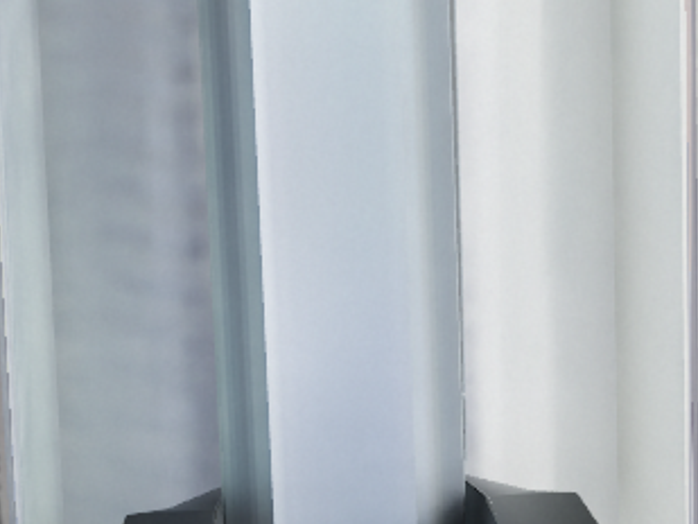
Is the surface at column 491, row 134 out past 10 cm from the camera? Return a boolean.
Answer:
True
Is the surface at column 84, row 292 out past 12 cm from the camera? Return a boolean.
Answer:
True
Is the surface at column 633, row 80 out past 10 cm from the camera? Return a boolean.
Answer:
True
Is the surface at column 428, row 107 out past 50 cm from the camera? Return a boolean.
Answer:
False
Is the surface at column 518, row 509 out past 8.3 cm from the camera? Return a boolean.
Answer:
True
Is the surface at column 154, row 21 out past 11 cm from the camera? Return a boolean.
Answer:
True
